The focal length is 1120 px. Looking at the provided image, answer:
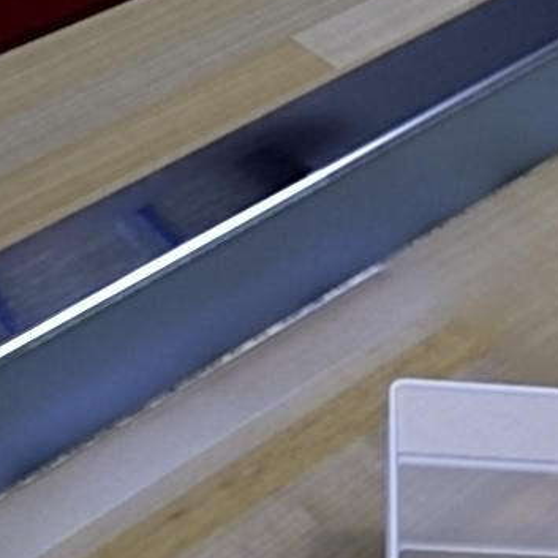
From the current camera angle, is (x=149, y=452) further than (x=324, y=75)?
No

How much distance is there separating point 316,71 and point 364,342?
185 mm

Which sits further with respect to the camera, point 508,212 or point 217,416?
point 508,212

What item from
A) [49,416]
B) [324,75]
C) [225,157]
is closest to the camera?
[49,416]

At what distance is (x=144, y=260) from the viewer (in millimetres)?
360

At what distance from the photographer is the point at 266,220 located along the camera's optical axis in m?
0.371

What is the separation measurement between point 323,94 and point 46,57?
0.232 meters

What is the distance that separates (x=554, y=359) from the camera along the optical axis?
0.358 metres

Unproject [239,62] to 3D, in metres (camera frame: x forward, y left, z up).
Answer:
(0.547, 0.020, 0.106)

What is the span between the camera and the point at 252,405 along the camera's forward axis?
1.226 ft

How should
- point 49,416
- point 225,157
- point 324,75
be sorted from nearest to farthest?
point 49,416
point 225,157
point 324,75

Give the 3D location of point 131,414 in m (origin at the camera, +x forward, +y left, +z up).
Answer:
(0.383, 0.048, -0.045)

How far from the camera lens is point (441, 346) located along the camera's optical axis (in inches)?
14.70

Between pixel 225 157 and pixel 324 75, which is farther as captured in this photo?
pixel 324 75

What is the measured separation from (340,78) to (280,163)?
0.178 ft

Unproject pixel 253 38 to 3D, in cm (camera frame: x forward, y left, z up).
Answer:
(56.2, 1.3, 12.2)

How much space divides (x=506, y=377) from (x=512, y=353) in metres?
0.010

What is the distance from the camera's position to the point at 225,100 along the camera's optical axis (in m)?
0.522

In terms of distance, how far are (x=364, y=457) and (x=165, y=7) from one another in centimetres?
34.4

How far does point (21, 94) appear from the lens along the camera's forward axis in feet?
1.865

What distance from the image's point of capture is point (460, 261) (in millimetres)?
403

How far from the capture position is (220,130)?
1.653ft

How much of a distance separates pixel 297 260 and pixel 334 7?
0.746 ft
